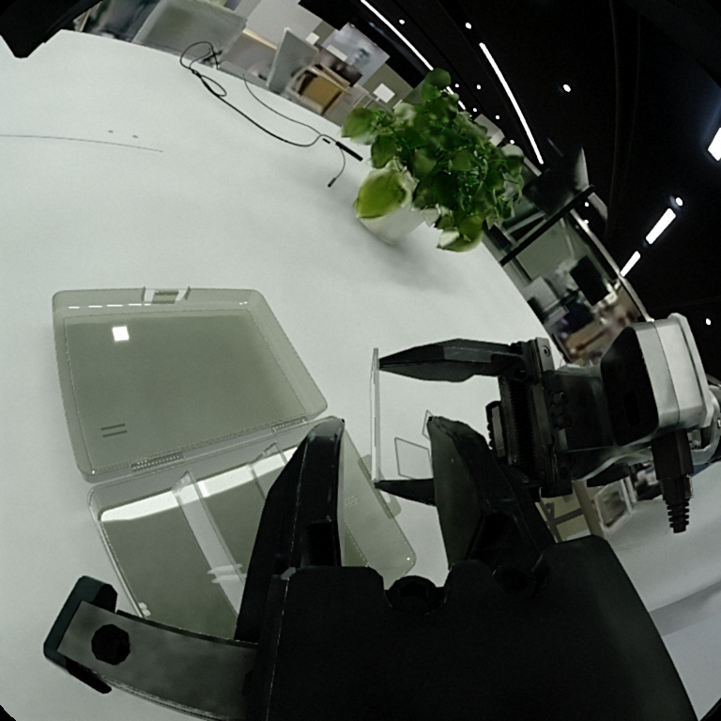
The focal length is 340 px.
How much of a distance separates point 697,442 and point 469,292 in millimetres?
725

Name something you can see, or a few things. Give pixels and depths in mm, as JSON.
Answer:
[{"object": "long clear divider", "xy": [205, 528], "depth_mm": 145}, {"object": "green plant", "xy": [421, 181], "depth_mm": 492}, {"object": "short clear divider", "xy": [375, 373], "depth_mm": 129}]

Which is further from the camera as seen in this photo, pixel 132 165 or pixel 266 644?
pixel 132 165

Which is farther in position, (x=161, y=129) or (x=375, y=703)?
(x=161, y=129)

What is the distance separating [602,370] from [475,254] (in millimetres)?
1254

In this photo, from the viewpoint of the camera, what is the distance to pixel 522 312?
129.5 centimetres

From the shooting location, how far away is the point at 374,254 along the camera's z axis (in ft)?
1.794

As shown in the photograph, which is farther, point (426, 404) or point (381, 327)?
point (381, 327)

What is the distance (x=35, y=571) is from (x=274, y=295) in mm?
297

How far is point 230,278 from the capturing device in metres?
0.295

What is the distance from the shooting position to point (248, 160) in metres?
0.454

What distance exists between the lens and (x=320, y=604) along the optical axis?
0.082 ft

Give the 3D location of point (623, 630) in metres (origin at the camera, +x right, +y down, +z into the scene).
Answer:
(0.024, 0.025, 0.018)

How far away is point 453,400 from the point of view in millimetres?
451

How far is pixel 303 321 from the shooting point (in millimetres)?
332

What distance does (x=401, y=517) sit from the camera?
27.2 centimetres

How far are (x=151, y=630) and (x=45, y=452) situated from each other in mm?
174

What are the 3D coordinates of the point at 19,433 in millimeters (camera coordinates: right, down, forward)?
(-183, 39, 116)
